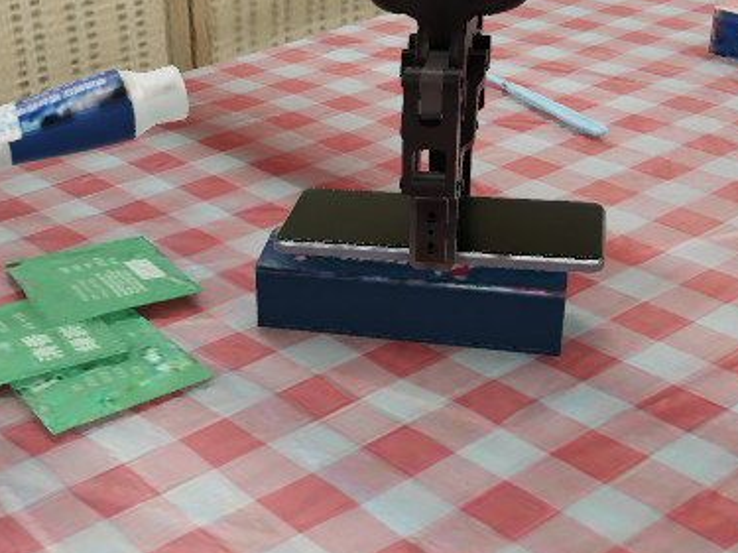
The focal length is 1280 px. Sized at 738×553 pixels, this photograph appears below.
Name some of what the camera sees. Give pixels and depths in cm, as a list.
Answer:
- black smartphone [491,235]: 64.6 cm

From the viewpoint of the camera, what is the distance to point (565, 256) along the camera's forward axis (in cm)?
62.3

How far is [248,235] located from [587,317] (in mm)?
216

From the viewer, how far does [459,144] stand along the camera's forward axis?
603 mm

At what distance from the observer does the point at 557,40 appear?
1.16 m

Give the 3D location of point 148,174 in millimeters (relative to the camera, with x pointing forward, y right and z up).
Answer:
(877, -152, 70)

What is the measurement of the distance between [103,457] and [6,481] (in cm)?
4.5

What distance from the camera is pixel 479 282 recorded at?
0.65 metres

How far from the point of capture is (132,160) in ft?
2.95

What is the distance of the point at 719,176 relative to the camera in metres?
0.88

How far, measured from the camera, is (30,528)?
522mm

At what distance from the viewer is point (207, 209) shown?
82.4cm

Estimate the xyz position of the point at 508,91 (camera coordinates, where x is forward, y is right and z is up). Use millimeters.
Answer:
(1022, 106, 142)

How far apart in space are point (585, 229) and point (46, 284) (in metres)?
0.29
